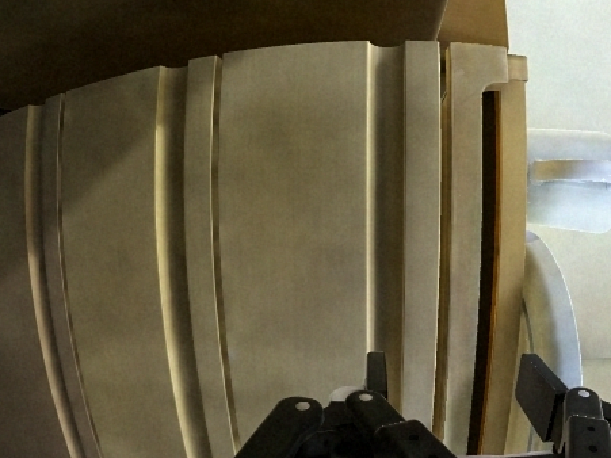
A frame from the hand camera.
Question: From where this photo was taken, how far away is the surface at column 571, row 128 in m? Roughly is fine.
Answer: approximately 0.87 m

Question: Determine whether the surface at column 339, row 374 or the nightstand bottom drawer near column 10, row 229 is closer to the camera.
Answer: the surface at column 339, row 374

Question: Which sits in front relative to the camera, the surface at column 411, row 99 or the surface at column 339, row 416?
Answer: the surface at column 339, row 416

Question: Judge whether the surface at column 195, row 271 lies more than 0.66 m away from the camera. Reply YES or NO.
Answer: NO

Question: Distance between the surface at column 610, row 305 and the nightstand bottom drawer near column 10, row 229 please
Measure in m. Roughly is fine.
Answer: approximately 1.22 m

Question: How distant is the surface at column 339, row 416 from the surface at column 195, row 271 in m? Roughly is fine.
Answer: approximately 0.18 m

